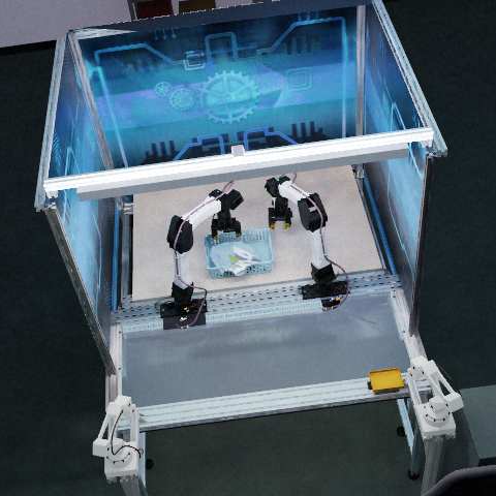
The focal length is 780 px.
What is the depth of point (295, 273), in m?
3.413
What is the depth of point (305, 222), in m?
3.081
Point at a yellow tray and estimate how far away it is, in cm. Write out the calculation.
Pixel: (392, 376)
Edges: (371, 382), (401, 378)
Span in pixels = √((401 - 371)² + (382 - 378)²) = 30 px
Physical span ≈ 11.7 cm
Depth = focal length × physical span / span in pixels = 780 × 11.7 / 30 = 304.2 cm
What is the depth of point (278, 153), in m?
2.450
